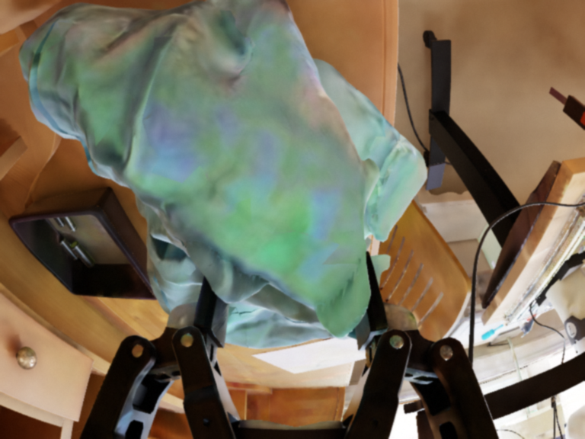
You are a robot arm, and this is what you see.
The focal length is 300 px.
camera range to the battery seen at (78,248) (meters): 0.343
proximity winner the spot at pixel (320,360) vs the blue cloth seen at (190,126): blue cloth seen at (190,126)
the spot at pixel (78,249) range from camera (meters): 0.345
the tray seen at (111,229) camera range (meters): 0.263
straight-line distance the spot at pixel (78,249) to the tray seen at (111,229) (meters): 0.149
